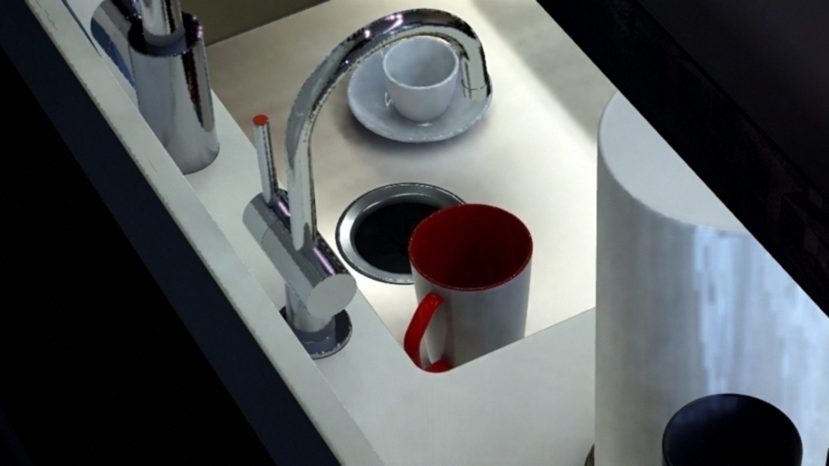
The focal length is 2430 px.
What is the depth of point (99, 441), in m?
2.147
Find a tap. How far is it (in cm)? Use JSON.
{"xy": [318, 274], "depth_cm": 155.8}
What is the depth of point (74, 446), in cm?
228.5
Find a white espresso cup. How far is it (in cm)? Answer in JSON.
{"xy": [429, 80], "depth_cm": 204.5}
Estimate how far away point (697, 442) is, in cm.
124.1
